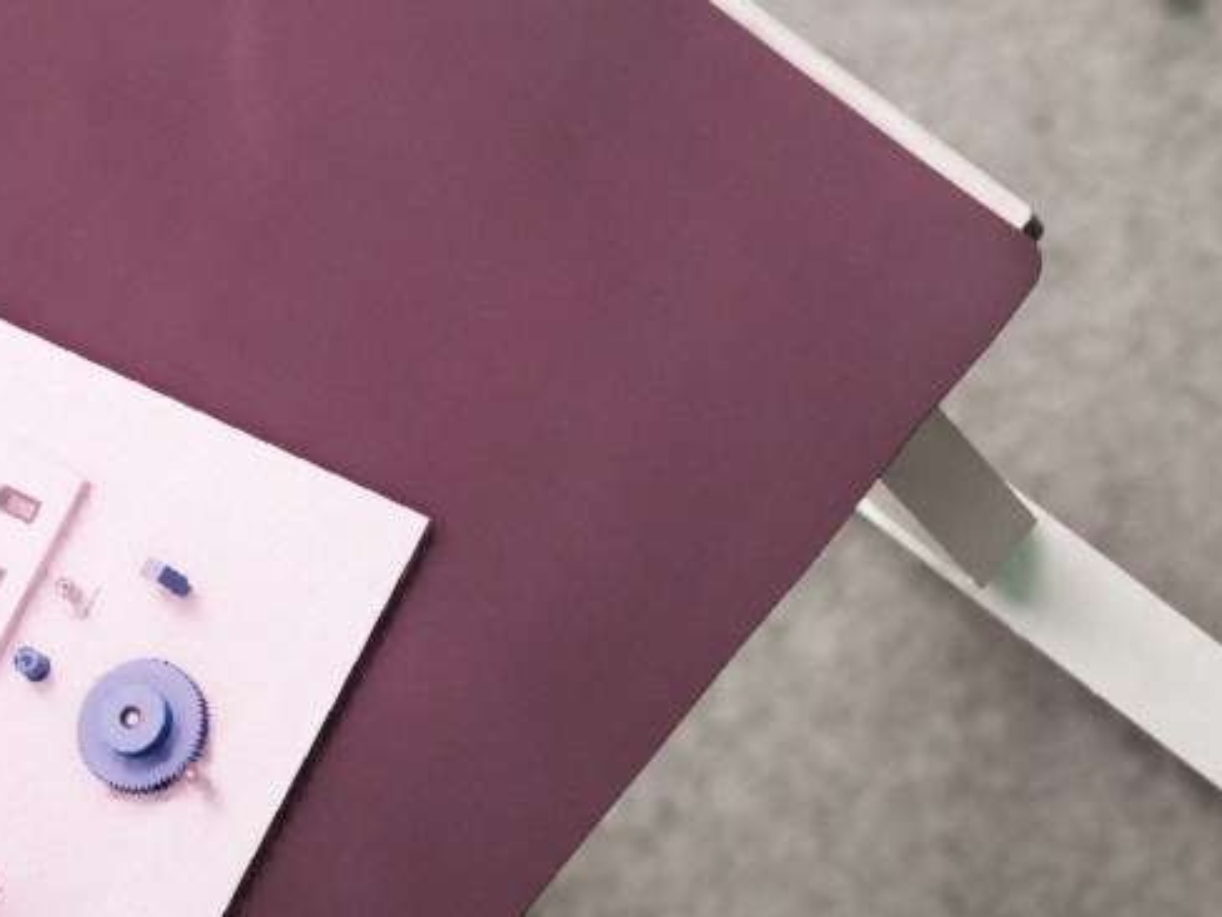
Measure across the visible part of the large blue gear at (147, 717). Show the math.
Real size ≈ 6.2 cm
Edges: (100, 781), (182, 671)
Apparent size = √((182 − 100)² + (781 − 671)²) = 137 px
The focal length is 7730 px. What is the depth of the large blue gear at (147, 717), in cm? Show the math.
Distance from the camera = focal length × real size ÷ apparent size = 7730 × 6.2 ÷ 137 = 349.8 cm
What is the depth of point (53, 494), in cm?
355.8
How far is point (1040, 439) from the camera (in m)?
4.34
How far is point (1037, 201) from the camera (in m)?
4.38
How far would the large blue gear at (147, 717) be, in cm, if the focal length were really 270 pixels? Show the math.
Distance from the camera = focal length × real size ÷ apparent size = 270 × 6.2 ÷ 137 = 12.2 cm
